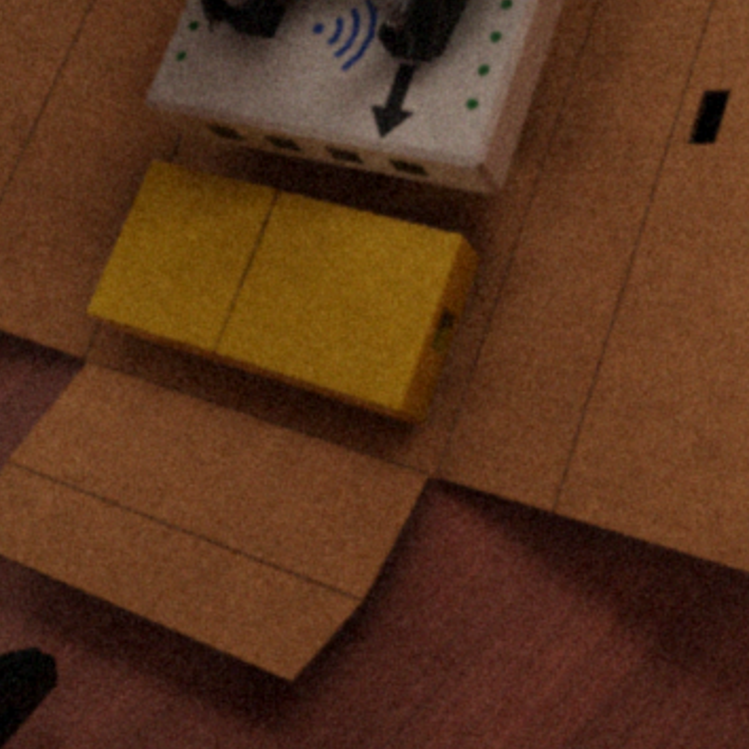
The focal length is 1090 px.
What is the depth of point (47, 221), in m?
0.418
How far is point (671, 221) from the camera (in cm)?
33.5
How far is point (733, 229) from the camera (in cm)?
31.9
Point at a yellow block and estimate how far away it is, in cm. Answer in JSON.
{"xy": [381, 276], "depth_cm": 35.8}
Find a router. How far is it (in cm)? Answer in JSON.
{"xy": [314, 7], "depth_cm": 36.9}
